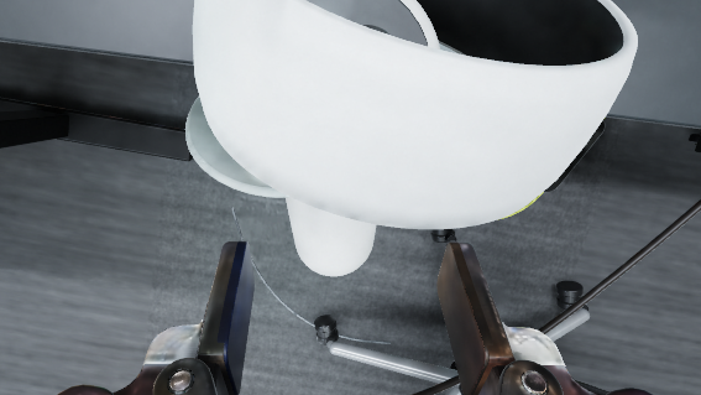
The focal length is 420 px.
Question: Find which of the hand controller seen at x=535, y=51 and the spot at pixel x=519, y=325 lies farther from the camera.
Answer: I'd go with the spot at pixel x=519, y=325.

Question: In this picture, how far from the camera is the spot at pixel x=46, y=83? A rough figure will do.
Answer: The spot at pixel x=46, y=83 sits about 86 centimetres away.

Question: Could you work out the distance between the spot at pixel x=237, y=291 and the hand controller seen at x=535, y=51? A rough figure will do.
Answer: Around 10 centimetres, point to point.

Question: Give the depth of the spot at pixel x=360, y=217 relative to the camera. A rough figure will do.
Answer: Roughly 7 centimetres.

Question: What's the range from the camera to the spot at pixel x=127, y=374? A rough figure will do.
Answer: Looks like 103 centimetres.

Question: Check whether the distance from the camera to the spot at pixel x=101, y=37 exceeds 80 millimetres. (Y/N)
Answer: Y.

